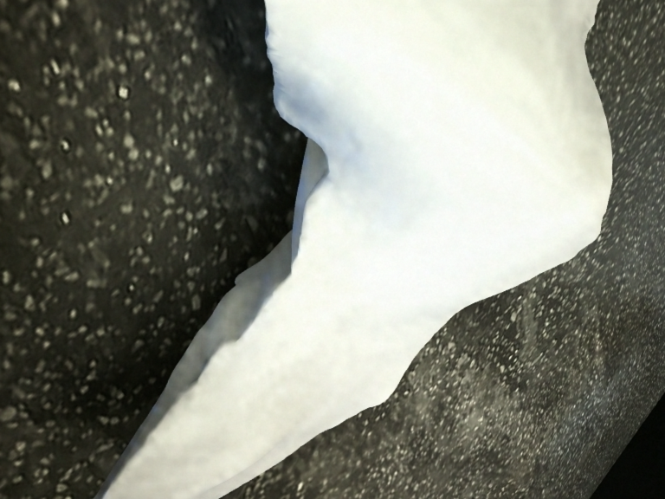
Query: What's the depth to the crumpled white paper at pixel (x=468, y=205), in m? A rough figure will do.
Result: The depth is 0.14 metres.
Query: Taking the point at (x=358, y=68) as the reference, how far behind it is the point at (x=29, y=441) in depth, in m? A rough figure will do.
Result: Looks like 0.04 metres.
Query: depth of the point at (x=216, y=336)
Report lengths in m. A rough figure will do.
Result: The camera is 0.16 metres from the point at (x=216, y=336).
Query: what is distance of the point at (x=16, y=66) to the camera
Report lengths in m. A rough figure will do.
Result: 0.14 metres.
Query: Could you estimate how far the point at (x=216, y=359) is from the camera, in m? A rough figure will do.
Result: About 0.15 metres.
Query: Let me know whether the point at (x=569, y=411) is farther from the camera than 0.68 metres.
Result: no
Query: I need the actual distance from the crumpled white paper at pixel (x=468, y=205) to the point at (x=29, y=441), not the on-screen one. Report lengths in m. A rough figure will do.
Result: It comes to 0.11 metres.
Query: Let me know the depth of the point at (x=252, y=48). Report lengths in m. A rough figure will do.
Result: It's roughly 0.18 metres from the lens.
